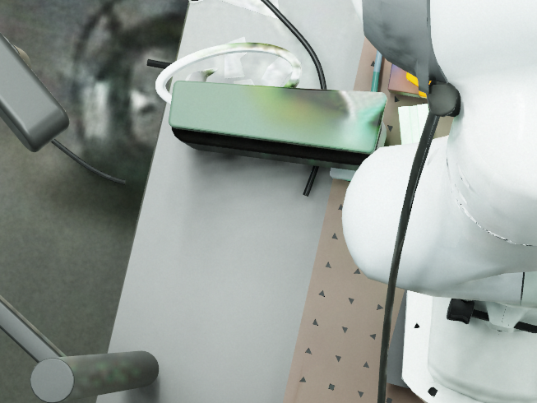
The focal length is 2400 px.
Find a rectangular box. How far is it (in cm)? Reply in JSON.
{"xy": [206, 112], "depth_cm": 197.7}
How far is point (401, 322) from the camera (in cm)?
201.7
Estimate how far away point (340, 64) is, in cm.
209.2
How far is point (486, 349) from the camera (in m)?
1.920
